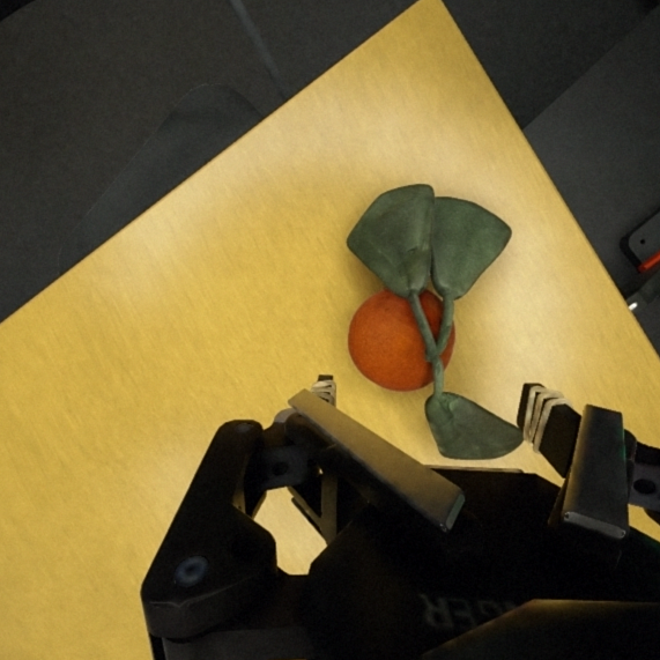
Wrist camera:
### How much distance separates the camera from pixel column 417, row 88? Measure in centimetres. Roughly is fine. Leave out the unit.
26

### Next: pixel column 39, row 314 or pixel column 401, row 343, which is closer to the camera?
pixel column 401, row 343

### Of pixel column 427, row 197 and pixel column 631, row 19, is the latter farther from the camera? True or false?
True

### Camera distance of pixel column 76, row 536? Measure in centimetres. Roughly is fine. Leave out the unit.
32

### camera to pixel column 577, row 145 distance pls
Measure in centimetres. Roughly is fine. Leave out the unit.
34

### If you stretched a string from pixel column 427, row 197 straight to pixel column 417, row 88, how long would it be? Measure in centimetres. Roughly is fine. Leave out the unit.
11

